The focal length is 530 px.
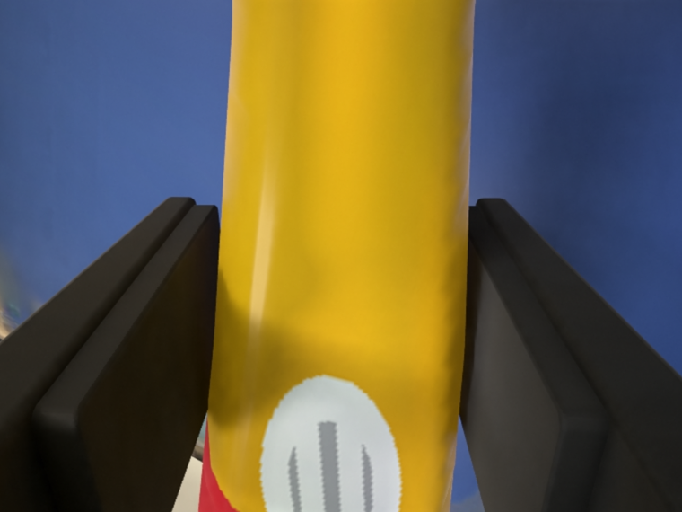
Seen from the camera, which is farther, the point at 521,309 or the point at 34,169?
the point at 34,169

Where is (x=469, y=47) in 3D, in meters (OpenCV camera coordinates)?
(0.011, -0.017, 0.043)

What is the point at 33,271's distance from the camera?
0.206m

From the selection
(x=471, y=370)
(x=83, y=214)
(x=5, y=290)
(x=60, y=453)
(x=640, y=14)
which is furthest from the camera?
(x=5, y=290)

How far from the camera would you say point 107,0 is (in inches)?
5.83

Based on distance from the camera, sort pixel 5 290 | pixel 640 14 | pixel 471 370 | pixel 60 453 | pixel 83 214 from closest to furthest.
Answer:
1. pixel 60 453
2. pixel 471 370
3. pixel 640 14
4. pixel 83 214
5. pixel 5 290

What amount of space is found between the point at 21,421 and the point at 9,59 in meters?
0.179

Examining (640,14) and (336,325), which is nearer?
(336,325)

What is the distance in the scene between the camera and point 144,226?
0.061m

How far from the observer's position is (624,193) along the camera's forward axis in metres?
0.115

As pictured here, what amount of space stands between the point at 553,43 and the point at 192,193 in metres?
0.107

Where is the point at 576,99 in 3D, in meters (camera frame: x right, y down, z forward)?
(0.050, -0.033, 0.112)

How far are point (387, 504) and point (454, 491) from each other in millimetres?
115

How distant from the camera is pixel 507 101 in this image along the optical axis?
0.117m

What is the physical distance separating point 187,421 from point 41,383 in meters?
0.024

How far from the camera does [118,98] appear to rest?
0.159 meters

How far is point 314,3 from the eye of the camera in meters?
0.039

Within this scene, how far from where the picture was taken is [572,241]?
123 mm

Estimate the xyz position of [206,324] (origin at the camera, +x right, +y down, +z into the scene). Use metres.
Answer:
(-0.017, 0.009, 0.066)

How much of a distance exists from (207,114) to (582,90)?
0.097 m

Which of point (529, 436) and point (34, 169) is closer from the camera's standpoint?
point (529, 436)

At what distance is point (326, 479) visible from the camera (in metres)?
0.061
